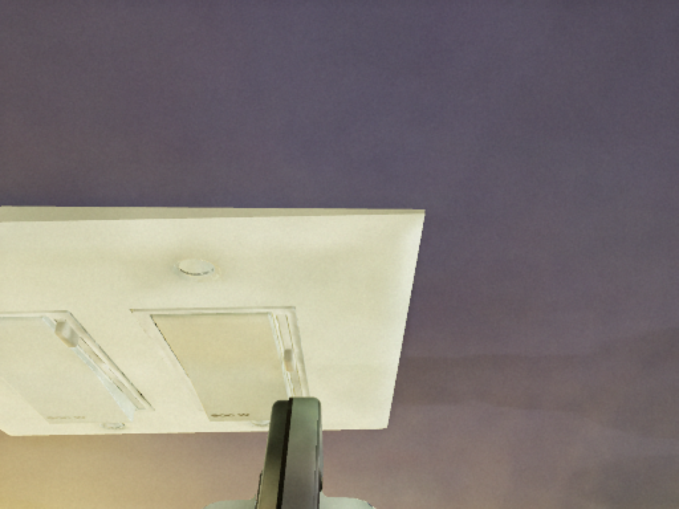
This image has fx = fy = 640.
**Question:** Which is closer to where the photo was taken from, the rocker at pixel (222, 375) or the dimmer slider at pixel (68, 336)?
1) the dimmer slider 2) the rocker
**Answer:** 1

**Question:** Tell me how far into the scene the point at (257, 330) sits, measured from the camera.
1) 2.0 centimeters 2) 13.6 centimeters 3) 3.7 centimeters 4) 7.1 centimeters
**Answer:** 2

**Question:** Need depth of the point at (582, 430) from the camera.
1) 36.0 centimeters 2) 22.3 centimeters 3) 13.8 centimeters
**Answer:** 2

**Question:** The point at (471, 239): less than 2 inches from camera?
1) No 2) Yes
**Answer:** 1

